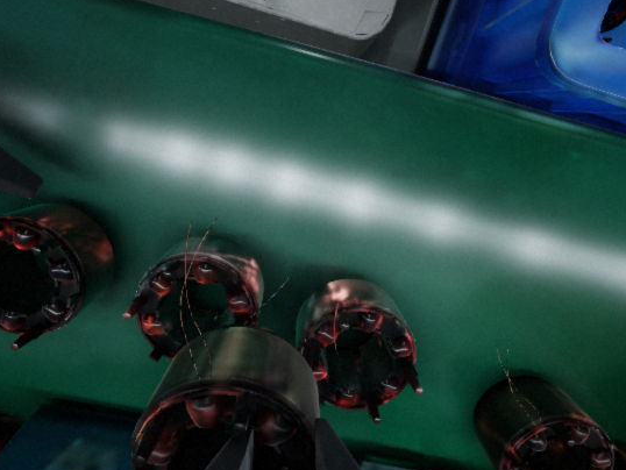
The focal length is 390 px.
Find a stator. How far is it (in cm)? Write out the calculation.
Pixel: (383, 377)
Opposite edges: (332, 280), (379, 405)
Size in the image = √((379 − 332)² + (405 − 280)²) = 134 px
True size ≈ 5.5 cm
Depth = focal length × true size ÷ size in the image = 390 × 5.5 ÷ 134 = 16.0 cm
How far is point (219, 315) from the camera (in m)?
0.181
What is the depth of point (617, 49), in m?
0.150
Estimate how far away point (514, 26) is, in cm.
21.0
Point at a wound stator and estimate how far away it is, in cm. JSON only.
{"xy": [560, 453], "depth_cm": 18.5}
